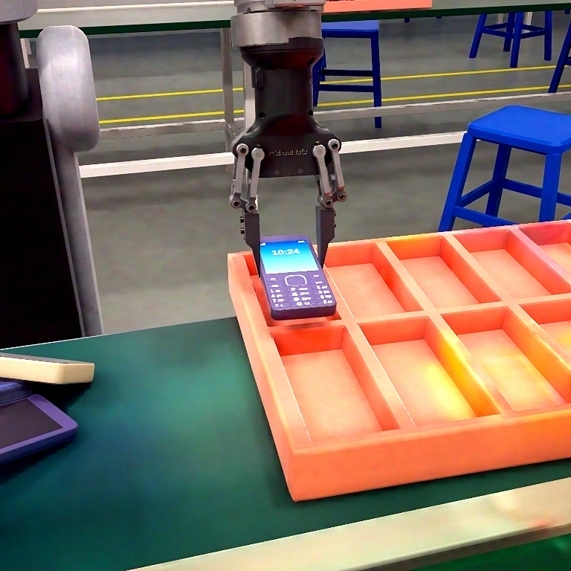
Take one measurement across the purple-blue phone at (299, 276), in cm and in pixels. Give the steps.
True size ≈ 5.6 cm
Opposite edges: (261, 280), (324, 274)
Apparent size = √((324 − 261)² + (280 − 274)²) = 63 px
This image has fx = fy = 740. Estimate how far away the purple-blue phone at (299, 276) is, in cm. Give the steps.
Depth = focal length × true size ÷ apparent size = 740 × 5.6 ÷ 63 = 65.8 cm
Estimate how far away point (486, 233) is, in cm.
79.8
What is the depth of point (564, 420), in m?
0.530
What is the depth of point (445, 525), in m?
0.490
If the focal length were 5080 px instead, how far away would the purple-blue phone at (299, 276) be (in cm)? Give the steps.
Depth = focal length × true size ÷ apparent size = 5080 × 5.6 ÷ 63 = 451.6 cm
